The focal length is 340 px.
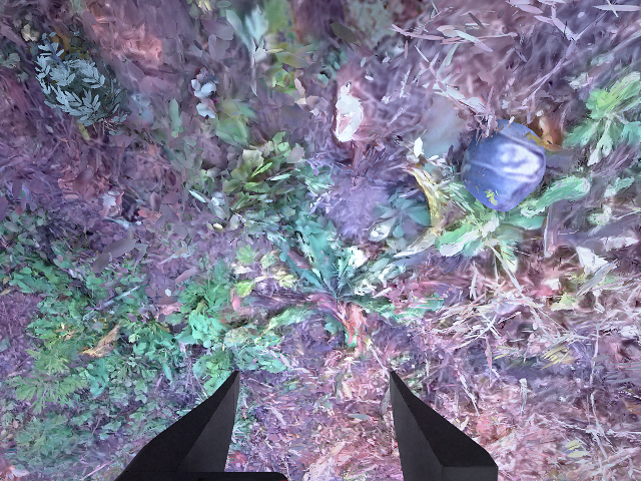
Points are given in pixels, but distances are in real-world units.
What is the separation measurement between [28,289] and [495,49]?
2.320 ft

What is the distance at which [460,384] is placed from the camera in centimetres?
52.3

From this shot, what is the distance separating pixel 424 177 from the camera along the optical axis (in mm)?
380

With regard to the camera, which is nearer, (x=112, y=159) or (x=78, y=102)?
(x=78, y=102)

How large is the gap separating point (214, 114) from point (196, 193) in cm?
8.7

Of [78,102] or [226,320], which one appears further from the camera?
[226,320]

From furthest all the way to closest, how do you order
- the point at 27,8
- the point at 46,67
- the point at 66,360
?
the point at 66,360 > the point at 27,8 > the point at 46,67

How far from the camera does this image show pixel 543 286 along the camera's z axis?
1.458 ft

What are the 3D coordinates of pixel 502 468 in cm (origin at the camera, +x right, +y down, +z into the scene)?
(29.6, 37.1, 55.8)

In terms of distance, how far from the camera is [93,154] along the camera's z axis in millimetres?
432

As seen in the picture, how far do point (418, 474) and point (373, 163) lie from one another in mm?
319

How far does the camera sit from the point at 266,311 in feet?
1.713

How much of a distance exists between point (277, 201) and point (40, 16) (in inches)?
12.73

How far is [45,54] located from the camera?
0.343 metres

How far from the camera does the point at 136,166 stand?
16.99 inches

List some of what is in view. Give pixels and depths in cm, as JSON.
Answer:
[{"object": "smooth rounded stone", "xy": [518, 164], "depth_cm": 36.4}]

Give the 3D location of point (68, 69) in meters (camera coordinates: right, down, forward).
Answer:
(-0.255, -0.173, 0.347)

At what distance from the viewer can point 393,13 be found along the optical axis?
13.29 inches
